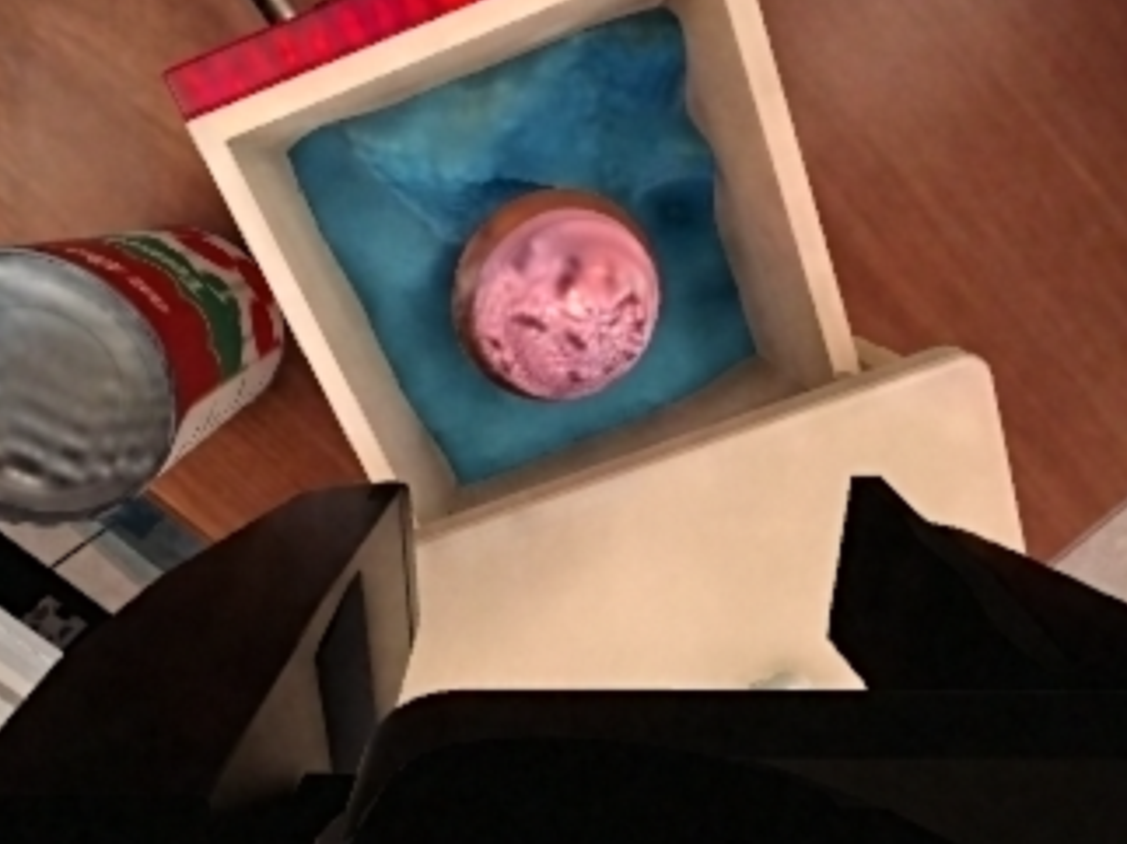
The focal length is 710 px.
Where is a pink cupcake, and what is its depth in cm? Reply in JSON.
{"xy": [533, 323], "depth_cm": 14.6}
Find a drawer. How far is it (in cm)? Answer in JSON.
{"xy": [323, 54], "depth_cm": 13.4}
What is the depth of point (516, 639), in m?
0.151
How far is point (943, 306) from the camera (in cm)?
24.2
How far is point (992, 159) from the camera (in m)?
0.230
